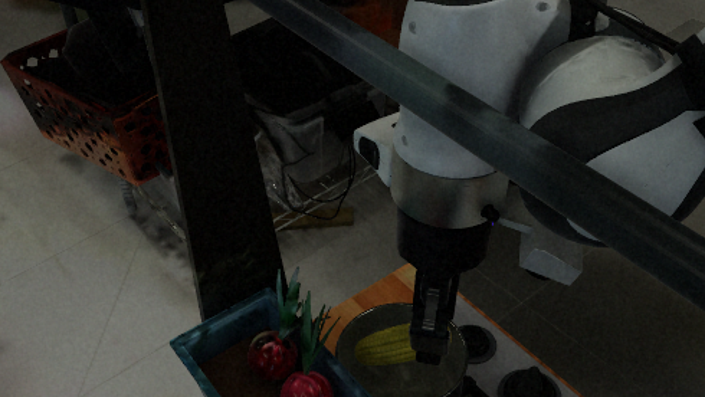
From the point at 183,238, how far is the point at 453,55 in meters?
1.249

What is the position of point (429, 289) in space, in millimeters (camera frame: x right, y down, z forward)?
(60, 72, 640)

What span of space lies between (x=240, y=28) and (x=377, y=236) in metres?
1.058

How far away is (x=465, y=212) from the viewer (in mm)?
579

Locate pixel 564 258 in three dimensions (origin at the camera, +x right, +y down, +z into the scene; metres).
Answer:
(0.147, 0.041, 0.569)

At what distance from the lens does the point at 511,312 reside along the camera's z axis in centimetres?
163.0

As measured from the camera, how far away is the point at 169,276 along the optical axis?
1753 mm

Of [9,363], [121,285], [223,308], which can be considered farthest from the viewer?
[121,285]

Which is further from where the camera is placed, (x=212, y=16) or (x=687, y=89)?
(x=212, y=16)

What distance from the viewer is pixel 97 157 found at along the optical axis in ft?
5.478

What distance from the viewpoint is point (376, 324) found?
2.605 feet

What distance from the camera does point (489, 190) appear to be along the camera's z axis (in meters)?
0.575

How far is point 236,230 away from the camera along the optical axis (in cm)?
66.6

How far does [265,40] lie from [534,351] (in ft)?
3.011

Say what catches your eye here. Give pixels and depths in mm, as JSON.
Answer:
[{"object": "stove knob", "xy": [538, 389], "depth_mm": 776}, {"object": "yellow corn plushy", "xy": [377, 344], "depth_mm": 734}, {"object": "red toy vegetable", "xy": [278, 361], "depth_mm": 654}]

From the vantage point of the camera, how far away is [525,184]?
299 mm

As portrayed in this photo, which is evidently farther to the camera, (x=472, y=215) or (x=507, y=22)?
(x=472, y=215)

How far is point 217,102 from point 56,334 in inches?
48.46
